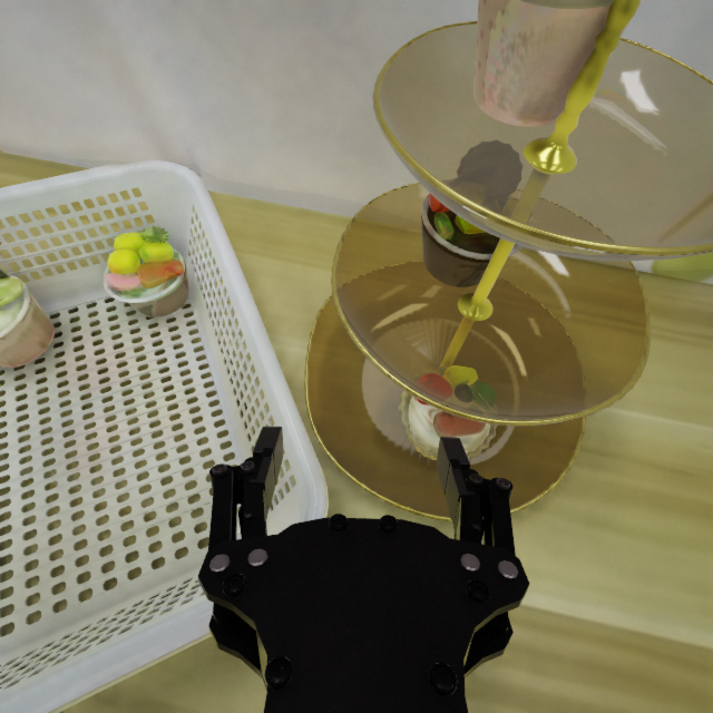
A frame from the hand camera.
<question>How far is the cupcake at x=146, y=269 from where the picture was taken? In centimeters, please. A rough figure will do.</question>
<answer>Maybe 34 centimeters.</answer>
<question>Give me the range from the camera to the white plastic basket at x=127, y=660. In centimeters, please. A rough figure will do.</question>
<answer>It's roughly 17 centimeters from the lens.</answer>
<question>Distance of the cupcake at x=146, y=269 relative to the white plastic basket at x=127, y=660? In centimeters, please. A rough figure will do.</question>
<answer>Looks like 27 centimeters.</answer>
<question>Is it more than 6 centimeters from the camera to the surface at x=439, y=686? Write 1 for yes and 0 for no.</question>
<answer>1</answer>
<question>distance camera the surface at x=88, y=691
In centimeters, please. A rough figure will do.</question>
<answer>It's about 17 centimeters away.</answer>
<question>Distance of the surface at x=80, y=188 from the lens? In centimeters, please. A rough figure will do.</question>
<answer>Around 32 centimeters.</answer>
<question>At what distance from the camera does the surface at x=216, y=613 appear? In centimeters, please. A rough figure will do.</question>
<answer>Approximately 12 centimeters.</answer>
